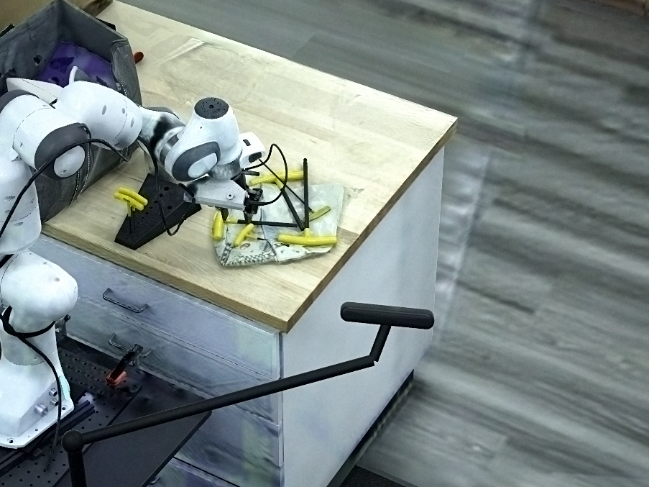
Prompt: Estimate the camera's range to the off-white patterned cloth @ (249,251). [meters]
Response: 3.81 meters

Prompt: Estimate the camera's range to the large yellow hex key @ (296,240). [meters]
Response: 3.84 meters

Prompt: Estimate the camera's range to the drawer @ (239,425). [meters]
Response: 3.99 meters

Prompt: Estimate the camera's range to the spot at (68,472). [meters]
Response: 3.52 meters

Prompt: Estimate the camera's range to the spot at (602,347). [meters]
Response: 4.87 meters

